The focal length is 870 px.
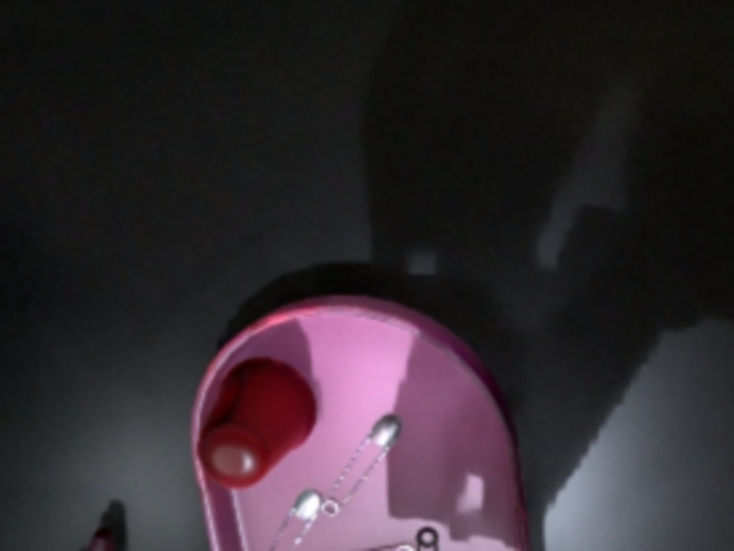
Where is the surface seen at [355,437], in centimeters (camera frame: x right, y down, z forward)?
(-0.2, 3.1, 17.8)

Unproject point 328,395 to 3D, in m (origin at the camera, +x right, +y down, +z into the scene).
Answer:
(-0.007, 0.022, 0.176)

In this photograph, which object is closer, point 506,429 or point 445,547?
point 506,429

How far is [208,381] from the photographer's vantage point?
0.17 meters

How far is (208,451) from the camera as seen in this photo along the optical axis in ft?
0.53

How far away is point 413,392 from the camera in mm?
171

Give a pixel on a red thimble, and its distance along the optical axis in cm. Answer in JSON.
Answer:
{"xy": [251, 440], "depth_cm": 15.9}

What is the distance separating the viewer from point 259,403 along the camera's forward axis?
165 mm

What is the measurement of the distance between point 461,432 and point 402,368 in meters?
0.02

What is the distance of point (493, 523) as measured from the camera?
0.18 m

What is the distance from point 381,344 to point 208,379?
0.03m

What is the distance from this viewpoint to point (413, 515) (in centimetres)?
18.1

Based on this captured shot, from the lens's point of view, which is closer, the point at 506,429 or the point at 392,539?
the point at 506,429

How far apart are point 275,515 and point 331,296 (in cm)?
5.2

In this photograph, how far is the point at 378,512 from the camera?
0.18 meters

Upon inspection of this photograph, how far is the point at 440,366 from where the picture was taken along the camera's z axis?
16.7 cm
